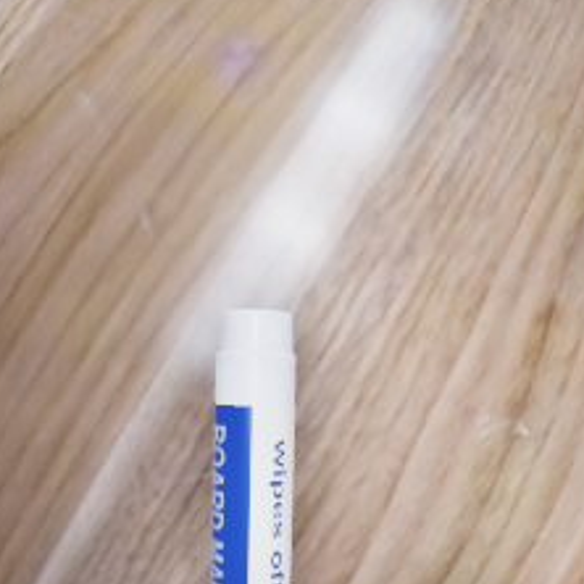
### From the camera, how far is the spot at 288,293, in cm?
About 13.7 cm.

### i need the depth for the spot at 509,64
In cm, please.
About 14.7 cm.

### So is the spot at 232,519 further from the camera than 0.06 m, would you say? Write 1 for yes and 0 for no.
1

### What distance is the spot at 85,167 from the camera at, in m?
About 0.141 m.

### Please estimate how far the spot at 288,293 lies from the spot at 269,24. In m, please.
About 0.071 m.

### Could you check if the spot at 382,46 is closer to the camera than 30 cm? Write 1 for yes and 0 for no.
1

